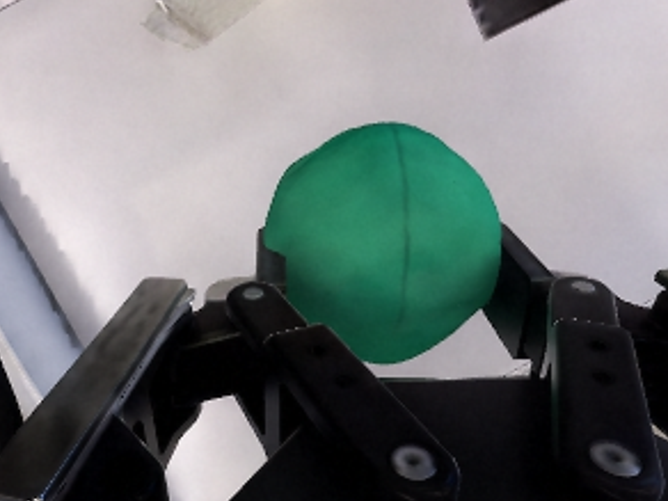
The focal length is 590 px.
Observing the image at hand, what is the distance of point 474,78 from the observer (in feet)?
0.85

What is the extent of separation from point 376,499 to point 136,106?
209 mm

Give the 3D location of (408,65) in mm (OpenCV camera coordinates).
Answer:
(28, -76, 256)

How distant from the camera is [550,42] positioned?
0.26 meters

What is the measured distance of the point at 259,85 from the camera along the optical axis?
0.25m

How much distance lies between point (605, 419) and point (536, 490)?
0.047 ft

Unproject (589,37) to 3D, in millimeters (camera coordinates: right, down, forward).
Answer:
(102, -87, 265)

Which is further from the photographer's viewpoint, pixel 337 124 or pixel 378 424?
pixel 337 124

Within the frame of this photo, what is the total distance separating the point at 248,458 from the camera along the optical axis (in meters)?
0.25

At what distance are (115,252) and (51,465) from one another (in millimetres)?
179

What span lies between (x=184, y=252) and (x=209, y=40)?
88 mm

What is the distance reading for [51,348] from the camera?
21.3 centimetres

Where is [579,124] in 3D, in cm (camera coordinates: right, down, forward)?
(10.0, -5.1, 26.4)

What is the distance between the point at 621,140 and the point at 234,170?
6.39 inches

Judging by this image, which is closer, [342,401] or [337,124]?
[342,401]

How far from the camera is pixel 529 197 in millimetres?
262

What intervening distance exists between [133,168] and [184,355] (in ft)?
0.49

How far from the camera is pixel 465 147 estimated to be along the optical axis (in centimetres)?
25.8

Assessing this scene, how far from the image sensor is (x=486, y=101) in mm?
260

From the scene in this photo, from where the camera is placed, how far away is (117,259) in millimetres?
238
